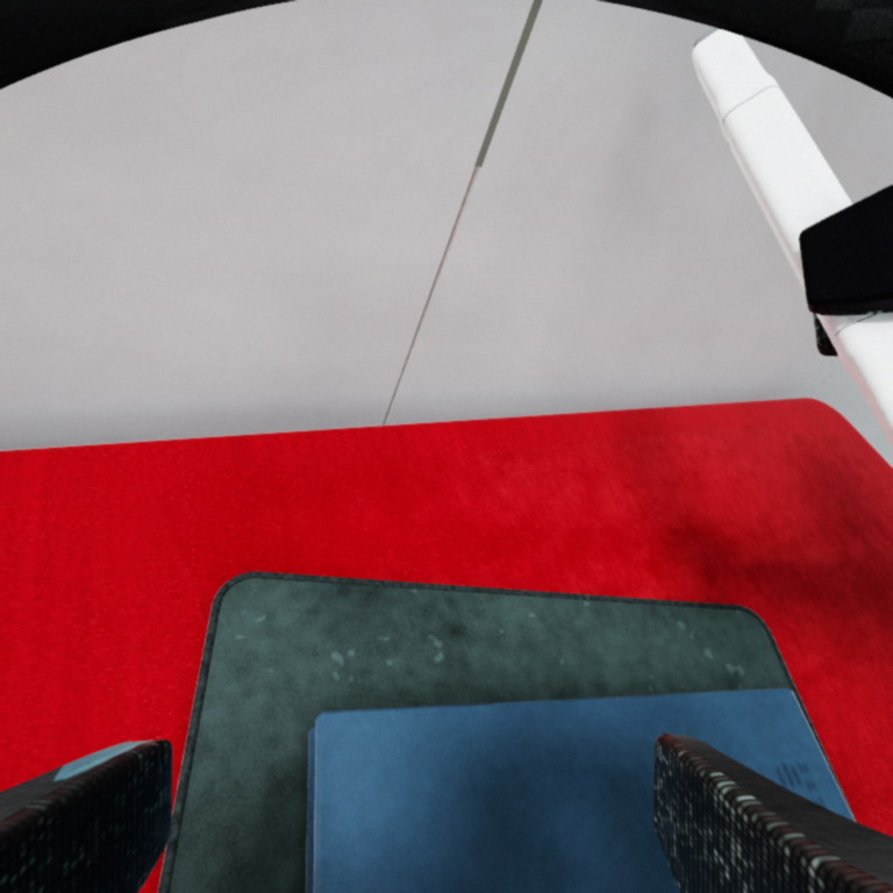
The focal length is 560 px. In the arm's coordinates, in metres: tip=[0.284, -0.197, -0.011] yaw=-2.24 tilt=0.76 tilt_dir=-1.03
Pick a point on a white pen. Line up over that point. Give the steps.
White pen: at (764, 124)
Going straight down, the gripper lands at: (340, 830)
Gap right in the image: about 0.068 m
Gap up in the image: about 0.144 m
Image right, in the arm's axes = (cos(yaw), sin(yaw)) = (cos(-2.24), sin(-2.24)) = (-0.620, -0.784)
Image up, in the arm's axes = (-sin(yaw), cos(yaw)) = (0.784, -0.620)
Move = gap right * image right + gap up * image up = 0.068 * (-0.620, -0.784) + 0.144 * (0.784, -0.620) = (0.071, -0.143) m
New position = tip + move = (0.284, -0.197) + (0.071, -0.143) = (0.355, -0.340) m
Distance to move = sqrt(0.071^2 + (-0.143)^2) = 0.160 m
Lined up before moving (within 0.02 m)? 0.160 >= 0.02, so no
